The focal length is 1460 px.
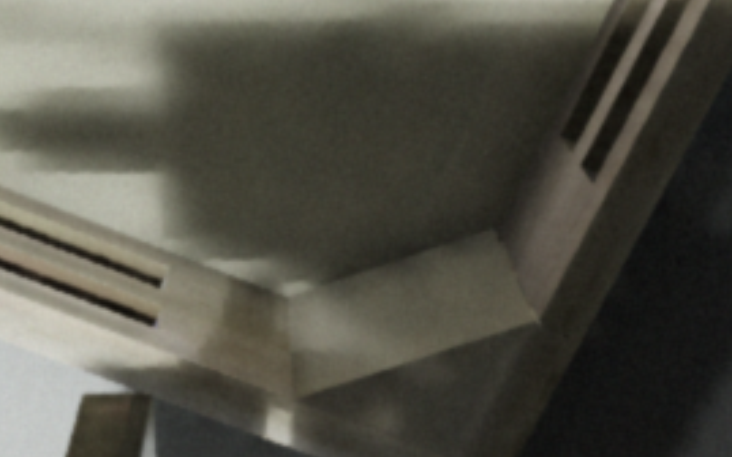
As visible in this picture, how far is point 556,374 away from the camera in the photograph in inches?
9.95

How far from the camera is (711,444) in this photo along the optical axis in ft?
1.040

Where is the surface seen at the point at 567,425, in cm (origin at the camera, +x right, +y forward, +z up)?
(4.3, 31.3, -4.2)

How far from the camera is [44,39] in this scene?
27.6 cm

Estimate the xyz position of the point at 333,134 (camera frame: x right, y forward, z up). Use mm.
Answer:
(-6, 286, 18)

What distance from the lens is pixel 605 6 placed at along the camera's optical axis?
28.1 centimetres

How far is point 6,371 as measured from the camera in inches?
11.84

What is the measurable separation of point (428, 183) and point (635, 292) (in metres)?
0.050

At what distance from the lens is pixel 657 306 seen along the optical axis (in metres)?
0.306

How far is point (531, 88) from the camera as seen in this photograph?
0.285m

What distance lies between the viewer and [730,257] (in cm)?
30.3

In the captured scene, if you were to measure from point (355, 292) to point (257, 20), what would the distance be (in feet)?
0.182

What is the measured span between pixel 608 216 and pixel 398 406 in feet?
0.156

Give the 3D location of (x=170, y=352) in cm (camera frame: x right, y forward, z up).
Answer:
(-3.3, 24.6, -2.1)

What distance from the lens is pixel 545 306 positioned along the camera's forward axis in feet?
0.817
